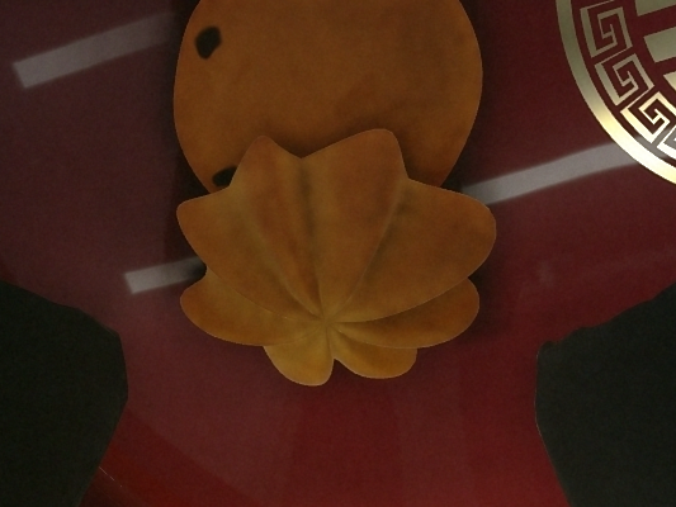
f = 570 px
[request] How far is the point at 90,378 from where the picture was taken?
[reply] Maybe 68 mm.
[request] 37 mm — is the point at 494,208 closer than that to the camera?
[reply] No.
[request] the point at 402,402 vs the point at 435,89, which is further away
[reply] That's the point at 402,402.
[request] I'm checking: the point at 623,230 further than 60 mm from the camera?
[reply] Yes.
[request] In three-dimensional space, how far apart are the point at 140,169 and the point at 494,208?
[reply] ~55 mm
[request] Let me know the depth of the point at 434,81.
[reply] 73 mm from the camera.
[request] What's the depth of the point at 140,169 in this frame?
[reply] The camera is 88 mm from the point at 140,169.
